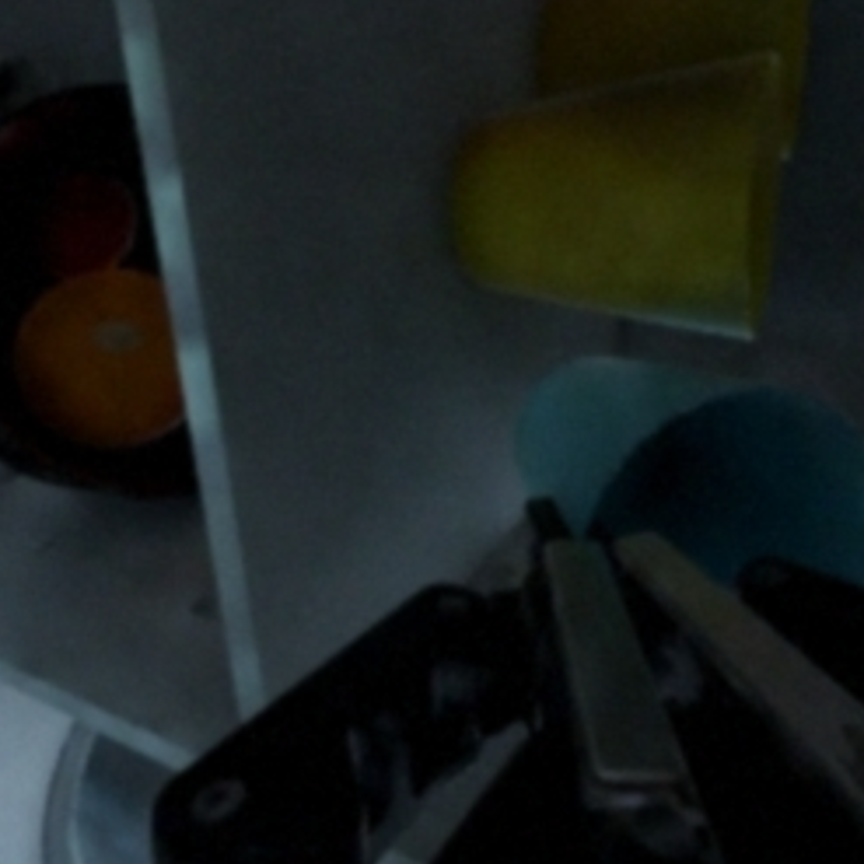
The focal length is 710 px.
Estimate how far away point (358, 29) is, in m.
0.164
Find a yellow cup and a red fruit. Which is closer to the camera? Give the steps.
Yellow cup: pixel (690, 236), depth ≈ 17.1 cm
Red fruit: pixel (99, 232), depth ≈ 28.8 cm
Depths: 17.1 < 28.8
Closer to the camera: yellow cup
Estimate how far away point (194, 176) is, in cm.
12.7
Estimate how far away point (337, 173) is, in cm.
16.2
